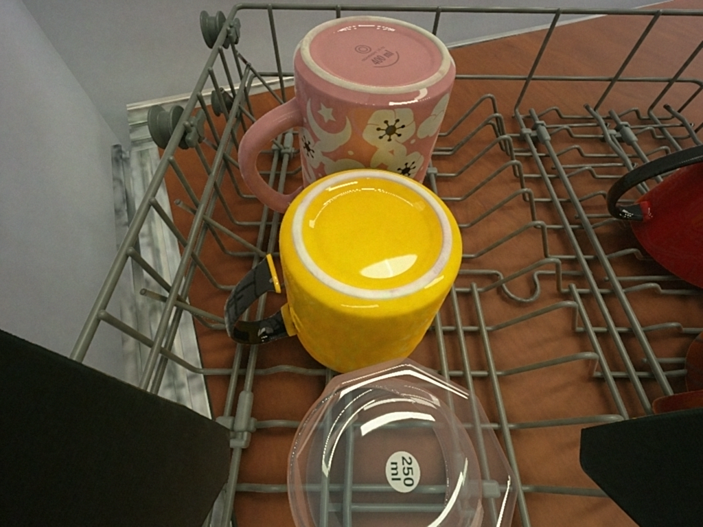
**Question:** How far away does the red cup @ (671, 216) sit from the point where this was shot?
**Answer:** about 8.4 inches

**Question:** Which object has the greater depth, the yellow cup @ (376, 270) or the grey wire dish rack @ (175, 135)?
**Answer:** the grey wire dish rack

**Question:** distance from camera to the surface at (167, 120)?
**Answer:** about 7.2 inches

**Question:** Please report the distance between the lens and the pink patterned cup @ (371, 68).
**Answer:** about 6.2 inches

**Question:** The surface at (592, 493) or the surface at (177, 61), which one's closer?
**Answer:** the surface at (592, 493)

